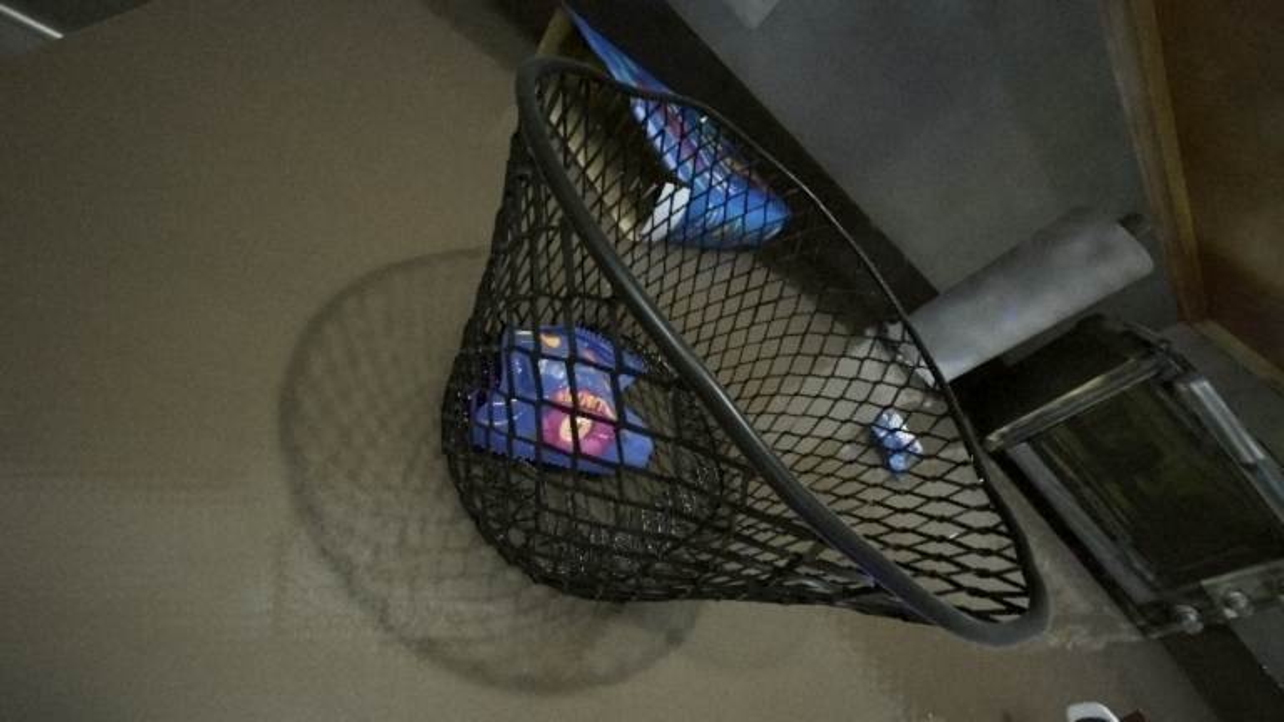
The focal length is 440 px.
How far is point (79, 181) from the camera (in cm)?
11.9
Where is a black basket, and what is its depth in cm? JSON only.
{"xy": [833, 532], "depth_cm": 5.1}
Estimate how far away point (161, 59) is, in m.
0.156
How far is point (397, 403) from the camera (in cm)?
14.1
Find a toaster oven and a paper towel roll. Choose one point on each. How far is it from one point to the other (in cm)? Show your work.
Toaster oven: pixel (1099, 478), depth: about 72.3 cm
Paper towel roll: pixel (952, 321), depth: about 68.7 cm
Difference in the image plane: about 37.0 cm
Depth difference = 72.3 - 68.7 = 3.6 cm
Total distance = sqrt(difference in the image plane^2 + depth difference^2) = sqrt(37.0^2 + 3.6^2) = 37.2 cm
